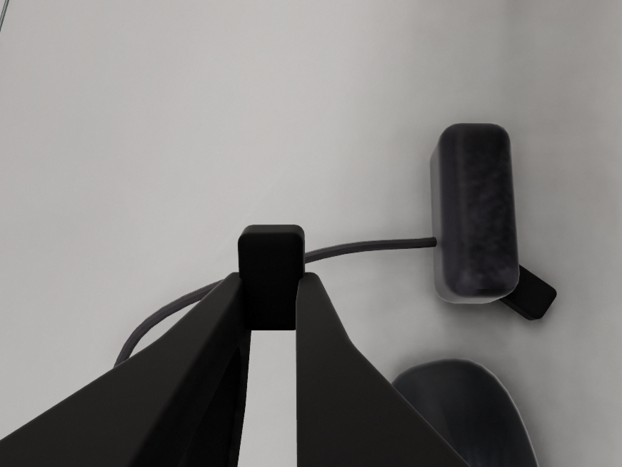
[request] Measured from the camera, is the black power adapter at pixel x=485, y=264 farther than the spot at x=146, y=229? Reply YES or NO.
[reply] NO
[request] camera to the small black plug at pixel x=260, y=262 distance pls
Give it in inches. Just the number.
[reply] 4.2
[request] The spot at x=290, y=272 and the spot at x=416, y=227: how much farther off is the second one? Give it in inches. Just the number.
[reply] 6.3
[request] Let me check the distance from the spot at x=131, y=215 to the spot at x=570, y=91. Give it in inches. Just the number.
[reply] 8.4
[request] Quick one: depth of the spot at x=601, y=177? Give it in inches. Just the number.
[reply] 10.7
[request] In three-dimensional space, how far apart are the small black plug at pixel x=260, y=262 and the black power adapter at pixel x=485, y=264? Give it in inches. Just the number.
[reply] 5.4
